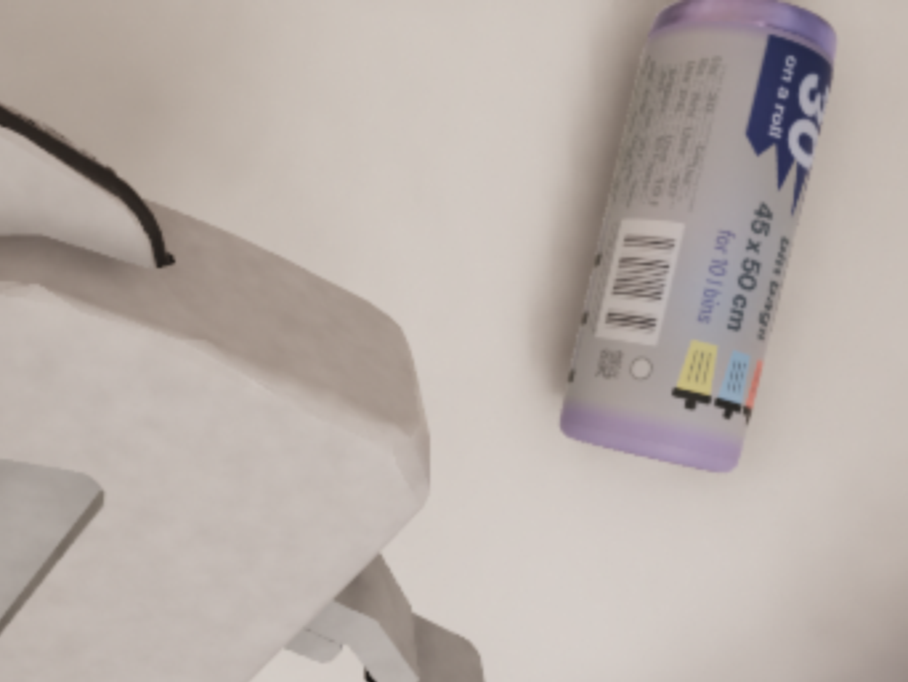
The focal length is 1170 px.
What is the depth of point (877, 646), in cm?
31.3
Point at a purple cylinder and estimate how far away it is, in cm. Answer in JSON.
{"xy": [681, 359], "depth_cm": 27.6}
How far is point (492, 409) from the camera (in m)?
0.333
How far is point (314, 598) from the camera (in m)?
0.177
